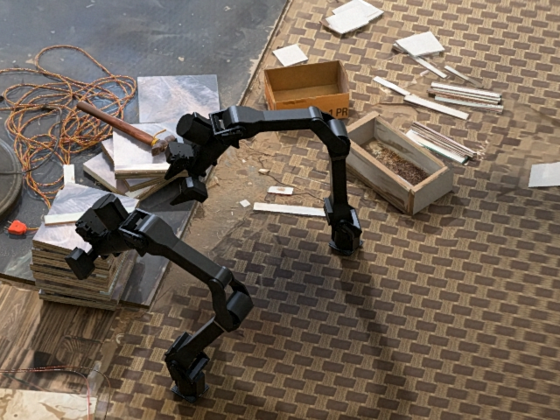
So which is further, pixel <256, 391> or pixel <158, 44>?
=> I'd go with pixel <158, 44>.
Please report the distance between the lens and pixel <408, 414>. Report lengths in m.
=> 4.35 metres from the camera.
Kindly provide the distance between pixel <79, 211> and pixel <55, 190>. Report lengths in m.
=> 0.34 metres or so.
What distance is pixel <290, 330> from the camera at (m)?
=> Pixel <290, 330> sits about 4.53 metres away.
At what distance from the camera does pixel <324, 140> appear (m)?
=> Pixel <324, 140> sits about 4.42 metres away.
